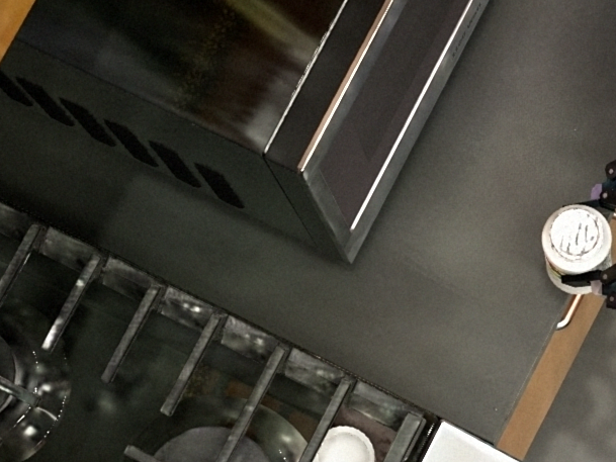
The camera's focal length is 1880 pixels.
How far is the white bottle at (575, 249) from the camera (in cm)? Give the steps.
Real size ≈ 5.1 cm
Endpoints: (543, 249), (610, 249)
Apparent size = 610 − 543 = 67 px
Distance from the camera = focal length × real size / apparent size = 1880 × 5.1 / 67 = 143.1 cm
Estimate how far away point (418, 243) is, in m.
1.59
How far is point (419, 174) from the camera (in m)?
1.61
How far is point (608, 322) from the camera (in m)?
2.42
